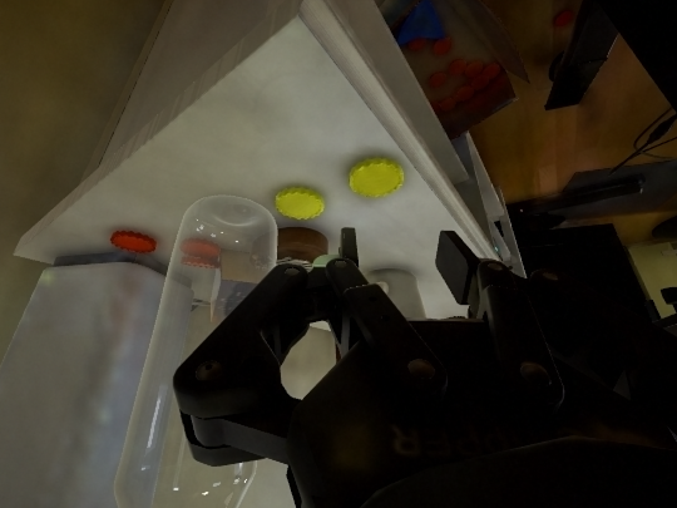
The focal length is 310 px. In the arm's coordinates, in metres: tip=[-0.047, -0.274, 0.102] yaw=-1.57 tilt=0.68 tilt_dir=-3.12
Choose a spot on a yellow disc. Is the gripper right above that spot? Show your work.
Yellow disc: pixel (380, 174)
Where the gripper would land: (389, 184)
Gap right in the image ≈ -0.007 m
Gap up in the image ≈ 0.009 m
Image right, in the arm's axes = (cos(yaw), sin(yaw)) = (cos(-1.57), sin(-1.57)) = (0.001, -1.000)
Image up, in the arm's axes = (-sin(yaw), cos(yaw)) = (1.000, 0.001)
Move = gap right × image right + gap up × image up = -0.007 × (0.001, -1.000) + 0.009 × (1.000, 0.001) = (0.009, 0.007) m
Goal = tip + move = (-0.047, -0.274) + (0.009, 0.007) = (-0.038, -0.267) m
Distance to move = √(0.009² + 0.007²) = 0.011 m
Lined up (within 0.02 m)? 0.011 < 0.02, so yes
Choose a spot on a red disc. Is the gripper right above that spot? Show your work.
Red disc: pixel (124, 236)
Where the gripper would land: (389, 184)
Gap right in the image ≈ -0.196 m
Gap up in the image ≈ -0.072 m
Image right, in the arm's axes = (cos(yaw), sin(yaw)) = (cos(-1.57), sin(-1.57)) = (0.001, -1.000)
Image up, in the arm's axes = (-sin(yaw), cos(yaw)) = (1.000, 0.001)
Move = gap right × image right + gap up × image up = -0.196 × (0.001, -1.000) + (-0.072) × (1.000, 0.001) = (-0.072, 0.196) m
Goal = tip + move = (-0.047, -0.274) + (-0.072, 0.196) = (-0.119, -0.078) m
Distance to move = √((-0.072)² + 0.196²) = 0.209 m
Lined up (within 0.02 m)? 0.209 ≥ 0.02, so no
